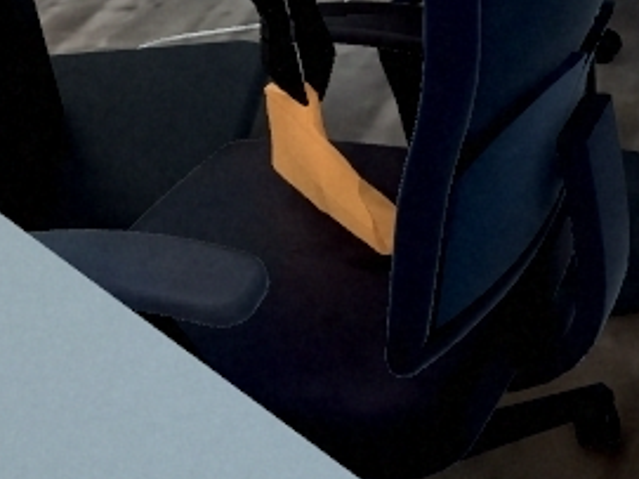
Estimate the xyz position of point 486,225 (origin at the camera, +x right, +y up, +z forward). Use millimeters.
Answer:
(139, 12, 1168)

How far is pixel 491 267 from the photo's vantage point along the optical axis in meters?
1.212

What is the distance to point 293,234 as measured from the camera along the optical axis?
147.9cm

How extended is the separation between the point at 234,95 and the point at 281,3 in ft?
2.523

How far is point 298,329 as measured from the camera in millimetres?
1331

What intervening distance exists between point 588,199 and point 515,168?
85 millimetres

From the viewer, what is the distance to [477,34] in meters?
0.973

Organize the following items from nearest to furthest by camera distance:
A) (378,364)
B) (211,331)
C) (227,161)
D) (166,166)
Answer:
(378,364)
(211,331)
(227,161)
(166,166)

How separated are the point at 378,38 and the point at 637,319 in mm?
682

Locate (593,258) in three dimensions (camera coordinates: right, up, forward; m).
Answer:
(0.240, -0.016, 1.236)

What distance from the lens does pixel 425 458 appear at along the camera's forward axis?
122.7 cm

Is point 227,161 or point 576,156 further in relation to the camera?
point 227,161

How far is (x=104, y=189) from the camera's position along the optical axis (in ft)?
6.208

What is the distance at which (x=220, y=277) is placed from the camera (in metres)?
1.122

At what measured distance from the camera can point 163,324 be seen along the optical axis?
45.16 inches

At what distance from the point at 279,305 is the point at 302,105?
0.645 feet

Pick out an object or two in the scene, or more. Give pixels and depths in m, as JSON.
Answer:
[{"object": "orange cloth", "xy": [321, 178], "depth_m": 1.408}]

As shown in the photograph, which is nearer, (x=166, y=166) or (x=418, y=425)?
(x=418, y=425)
